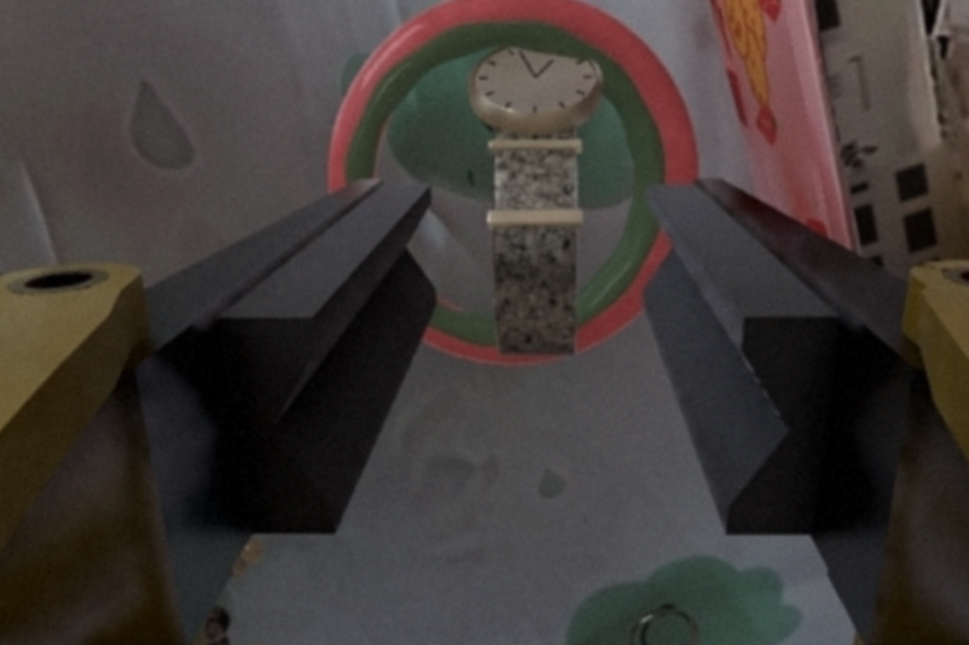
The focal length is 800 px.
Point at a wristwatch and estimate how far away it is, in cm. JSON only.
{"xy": [543, 235], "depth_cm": 15.1}
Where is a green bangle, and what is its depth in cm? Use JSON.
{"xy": [359, 159], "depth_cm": 16.0}
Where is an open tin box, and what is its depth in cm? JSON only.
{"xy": [777, 99], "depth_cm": 17.2}
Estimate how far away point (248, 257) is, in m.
0.08
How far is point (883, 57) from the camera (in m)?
0.19
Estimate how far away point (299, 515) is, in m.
0.07
